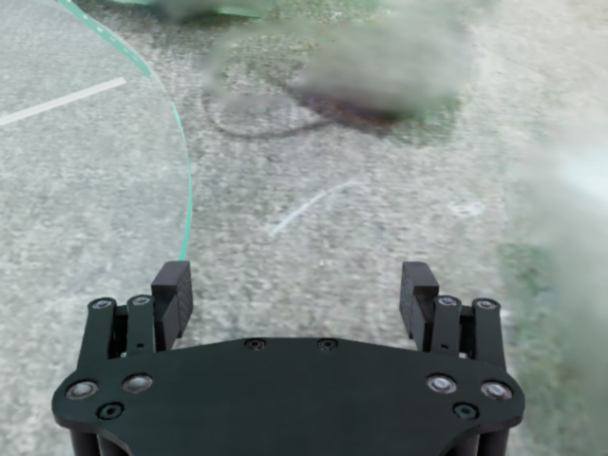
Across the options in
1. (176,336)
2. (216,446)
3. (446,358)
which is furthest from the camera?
(176,336)

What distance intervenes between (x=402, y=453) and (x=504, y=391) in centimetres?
2.8

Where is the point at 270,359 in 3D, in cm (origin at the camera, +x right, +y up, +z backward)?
(-0.7, -2.8, -10.4)

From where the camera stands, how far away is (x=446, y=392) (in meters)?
0.09

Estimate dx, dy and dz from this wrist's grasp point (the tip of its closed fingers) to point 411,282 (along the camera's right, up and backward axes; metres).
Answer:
(0.035, 0.004, 0.015)

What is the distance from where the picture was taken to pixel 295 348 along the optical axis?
0.354 feet

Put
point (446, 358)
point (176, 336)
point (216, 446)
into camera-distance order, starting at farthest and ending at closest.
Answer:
point (176, 336), point (446, 358), point (216, 446)

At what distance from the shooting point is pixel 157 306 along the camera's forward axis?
0.14m

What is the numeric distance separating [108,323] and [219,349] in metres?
0.04

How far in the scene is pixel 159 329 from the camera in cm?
13.1

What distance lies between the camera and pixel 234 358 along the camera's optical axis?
104 millimetres

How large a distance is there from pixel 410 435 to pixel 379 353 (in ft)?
0.08

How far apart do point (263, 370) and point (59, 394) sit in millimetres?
39

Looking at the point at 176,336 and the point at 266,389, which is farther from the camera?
the point at 176,336

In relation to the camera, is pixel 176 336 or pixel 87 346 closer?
pixel 87 346

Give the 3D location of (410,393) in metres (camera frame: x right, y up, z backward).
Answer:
(0.020, -0.032, -0.093)

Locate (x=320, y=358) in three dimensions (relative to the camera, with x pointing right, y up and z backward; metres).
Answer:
(0.004, -0.028, -0.104)

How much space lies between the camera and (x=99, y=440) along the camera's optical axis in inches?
3.49

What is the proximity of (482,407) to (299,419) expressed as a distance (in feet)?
0.11

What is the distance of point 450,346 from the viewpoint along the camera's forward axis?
0.12 meters

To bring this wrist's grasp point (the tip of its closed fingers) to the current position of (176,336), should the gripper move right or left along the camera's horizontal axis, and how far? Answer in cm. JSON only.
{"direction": "left", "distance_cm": 3.5}

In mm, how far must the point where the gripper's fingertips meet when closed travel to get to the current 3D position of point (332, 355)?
57

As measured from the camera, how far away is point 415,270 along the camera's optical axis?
15.4 centimetres

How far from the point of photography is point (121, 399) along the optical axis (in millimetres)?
92

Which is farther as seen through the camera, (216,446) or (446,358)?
(446,358)
